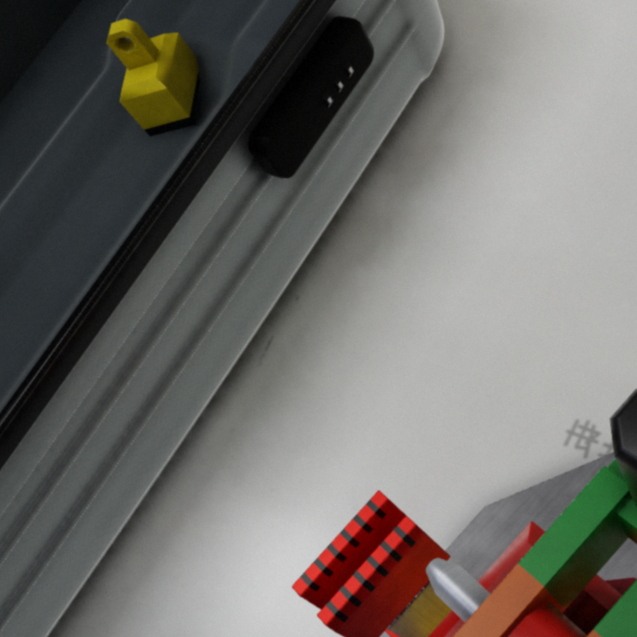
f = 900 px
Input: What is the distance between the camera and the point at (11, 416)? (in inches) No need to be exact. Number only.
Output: 14
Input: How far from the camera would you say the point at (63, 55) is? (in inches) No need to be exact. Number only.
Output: 26
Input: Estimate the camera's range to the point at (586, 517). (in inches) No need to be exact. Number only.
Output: 7
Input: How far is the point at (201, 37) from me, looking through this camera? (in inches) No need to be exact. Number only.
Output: 22
